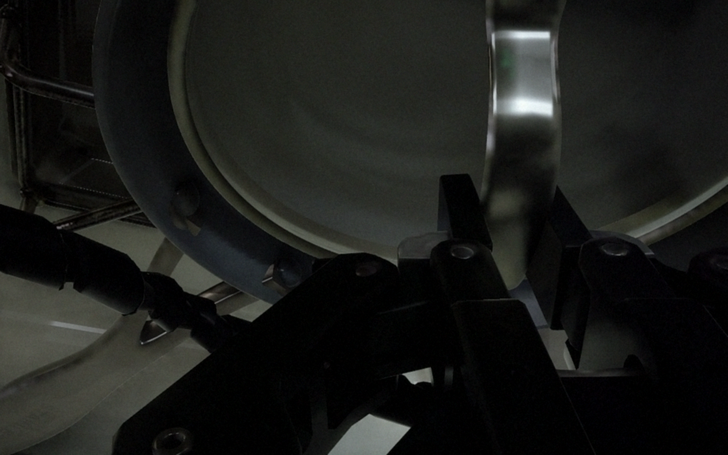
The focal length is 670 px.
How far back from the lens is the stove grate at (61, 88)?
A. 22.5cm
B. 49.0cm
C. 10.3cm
A.
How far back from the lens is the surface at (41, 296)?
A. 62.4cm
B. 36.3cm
B.
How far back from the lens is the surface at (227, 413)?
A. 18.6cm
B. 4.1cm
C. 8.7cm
C.
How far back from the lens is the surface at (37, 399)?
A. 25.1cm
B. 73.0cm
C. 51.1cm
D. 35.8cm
A.
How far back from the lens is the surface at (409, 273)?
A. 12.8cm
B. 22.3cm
A.
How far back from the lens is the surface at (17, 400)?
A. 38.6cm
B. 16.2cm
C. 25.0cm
C.
